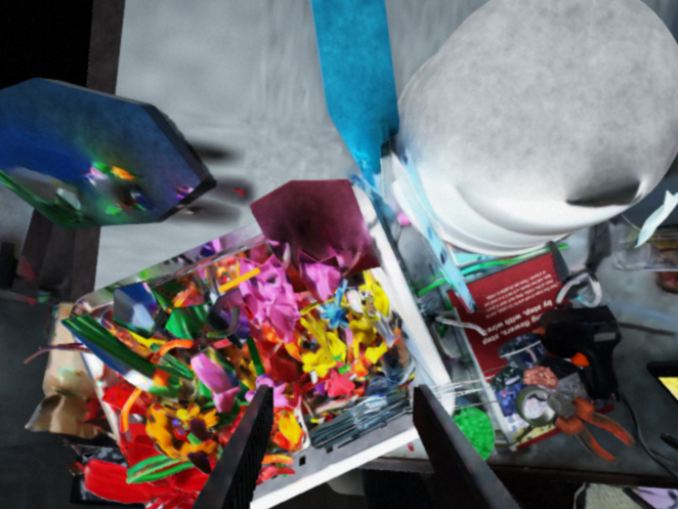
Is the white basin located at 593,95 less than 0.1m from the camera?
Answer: No.
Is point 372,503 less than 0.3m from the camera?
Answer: No.
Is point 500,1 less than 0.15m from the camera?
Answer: No.
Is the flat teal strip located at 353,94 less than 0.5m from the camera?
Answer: Yes.
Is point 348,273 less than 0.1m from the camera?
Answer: No.
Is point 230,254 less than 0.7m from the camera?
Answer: Yes.
